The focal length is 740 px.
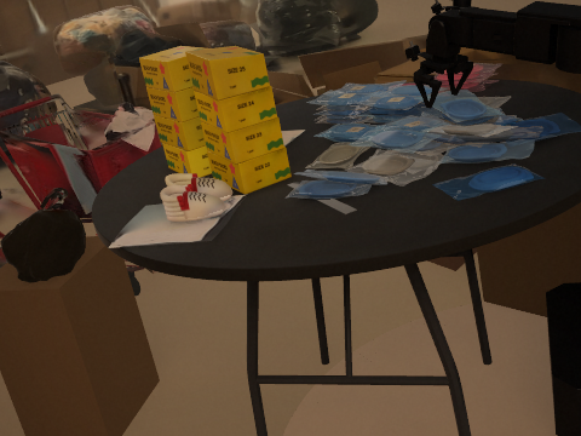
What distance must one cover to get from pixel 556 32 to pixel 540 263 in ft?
4.817

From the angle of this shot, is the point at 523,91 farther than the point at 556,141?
Yes

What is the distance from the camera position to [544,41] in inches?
58.13

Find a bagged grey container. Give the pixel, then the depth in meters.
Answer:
[346, 159], 1.952 meters

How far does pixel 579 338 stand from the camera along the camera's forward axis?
2278 millimetres

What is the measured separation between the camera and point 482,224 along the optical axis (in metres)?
1.472

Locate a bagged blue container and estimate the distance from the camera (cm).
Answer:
(466,184), 164.0 cm

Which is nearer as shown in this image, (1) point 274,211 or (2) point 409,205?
(2) point 409,205

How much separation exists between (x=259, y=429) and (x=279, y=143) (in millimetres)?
812

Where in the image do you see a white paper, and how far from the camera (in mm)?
(156, 224), 1799 mm

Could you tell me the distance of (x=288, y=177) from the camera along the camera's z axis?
1.941 metres

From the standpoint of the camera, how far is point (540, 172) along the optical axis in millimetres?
1665

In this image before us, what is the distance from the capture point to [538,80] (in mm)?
2509

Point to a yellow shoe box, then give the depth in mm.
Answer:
[188,130], 2029 mm

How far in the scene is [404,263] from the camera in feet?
4.702

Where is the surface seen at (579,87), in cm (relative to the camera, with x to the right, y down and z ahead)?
(93.2, -42.0, 241.7)

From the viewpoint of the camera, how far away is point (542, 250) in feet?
9.034

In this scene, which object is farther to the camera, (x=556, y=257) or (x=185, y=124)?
(x=556, y=257)

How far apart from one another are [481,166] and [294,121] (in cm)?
84.4

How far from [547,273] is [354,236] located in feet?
4.941

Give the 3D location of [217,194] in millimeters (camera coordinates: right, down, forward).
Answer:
(-181, -58, 1832)
